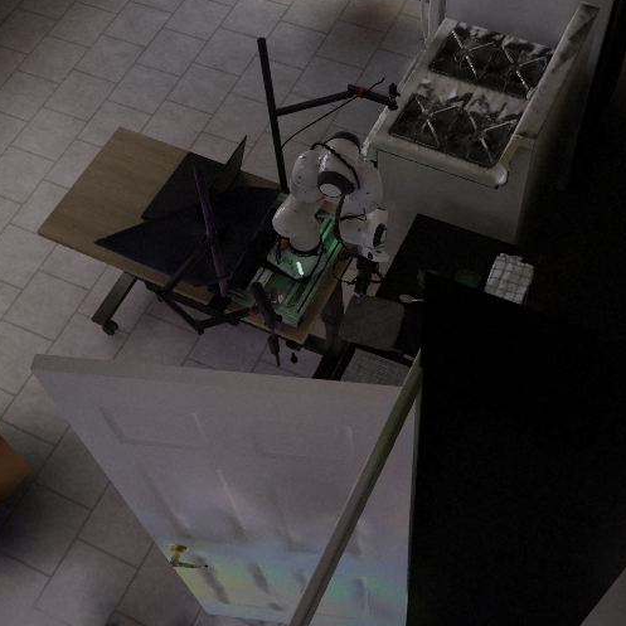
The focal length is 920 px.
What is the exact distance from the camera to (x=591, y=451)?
1.647 metres

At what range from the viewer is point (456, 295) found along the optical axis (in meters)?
1.428

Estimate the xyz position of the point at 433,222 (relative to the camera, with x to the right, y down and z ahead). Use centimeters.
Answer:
(46.9, -35.2, 355.2)

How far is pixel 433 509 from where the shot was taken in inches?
89.43

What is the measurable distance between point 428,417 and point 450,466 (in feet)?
0.696

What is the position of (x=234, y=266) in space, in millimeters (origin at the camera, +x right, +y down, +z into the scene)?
(-285, -170, 3343)

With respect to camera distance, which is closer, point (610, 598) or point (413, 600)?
point (610, 598)

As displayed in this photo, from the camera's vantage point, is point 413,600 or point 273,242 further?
point 273,242

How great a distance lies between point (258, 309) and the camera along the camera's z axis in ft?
9.493

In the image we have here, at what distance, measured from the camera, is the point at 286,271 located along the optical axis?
11.215 ft

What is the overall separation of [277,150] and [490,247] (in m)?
0.888

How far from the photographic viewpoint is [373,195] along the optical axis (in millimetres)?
2912

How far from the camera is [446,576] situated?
2.691 metres

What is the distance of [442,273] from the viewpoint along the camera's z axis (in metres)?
3.427

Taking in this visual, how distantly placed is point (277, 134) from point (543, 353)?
215.2cm

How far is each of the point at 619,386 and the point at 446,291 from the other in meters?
0.307

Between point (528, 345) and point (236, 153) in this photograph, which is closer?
point (528, 345)
